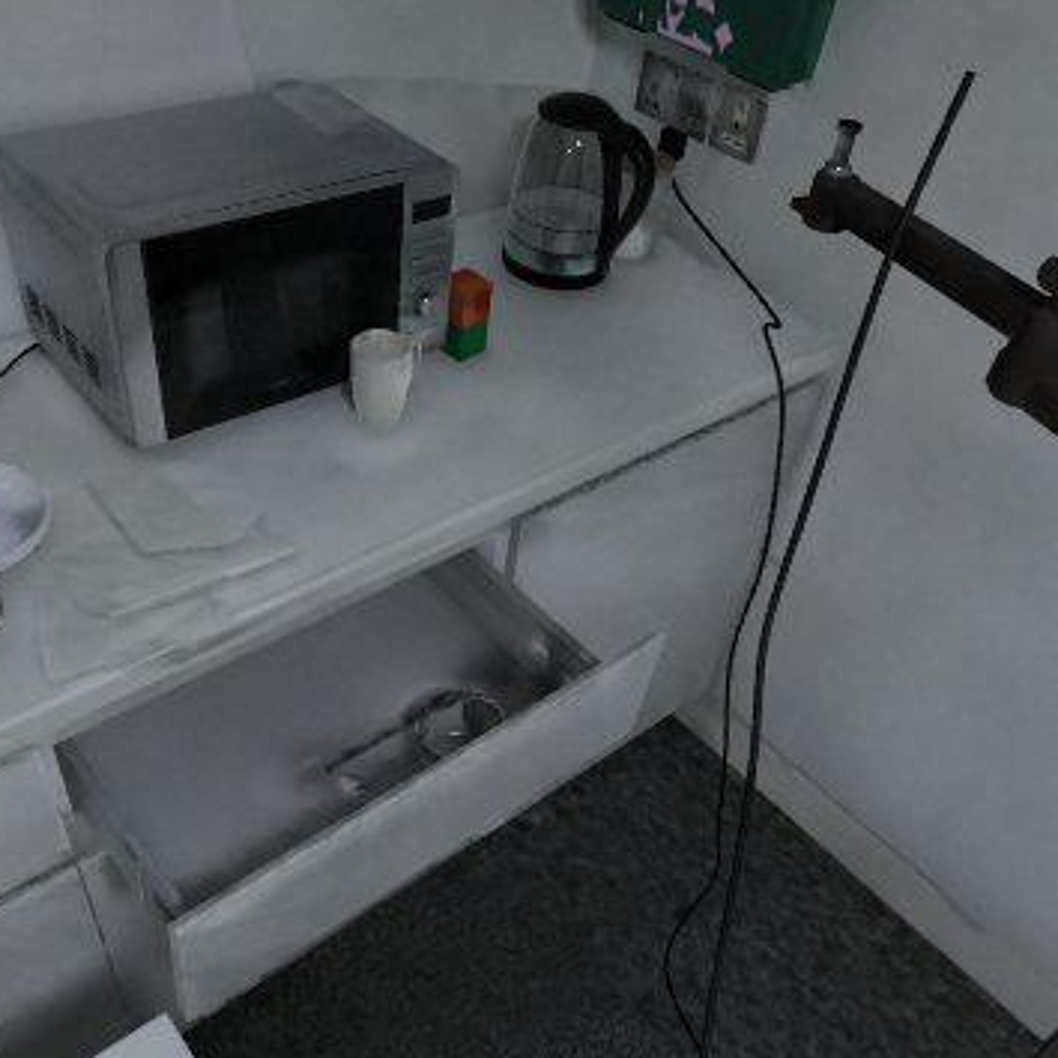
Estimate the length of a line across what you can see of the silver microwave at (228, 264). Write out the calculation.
Physical size ≈ 51.3 cm
Opposite edges: (21, 299), (454, 227)
Size in the image = √((454 − 21)² + (299 − 227)²) = 439 px
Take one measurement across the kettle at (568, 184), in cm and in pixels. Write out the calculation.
Physical size ≈ 19.4 cm
Opposite edges: (517, 167), (645, 210)
Size in the image = √((645 − 517)² + (210 − 167)²) = 135 px
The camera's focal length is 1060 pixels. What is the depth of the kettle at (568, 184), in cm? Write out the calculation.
Distance = focal length × physical size / size in the image = 1060 × 19.4 / 135 = 152.3 cm
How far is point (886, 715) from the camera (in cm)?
176.3
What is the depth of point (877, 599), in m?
1.68
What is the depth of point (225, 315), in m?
1.14
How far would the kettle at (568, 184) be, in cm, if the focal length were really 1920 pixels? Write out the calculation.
Distance = focal length × physical size / size in the image = 1920 × 19.4 / 135 = 275.9 cm
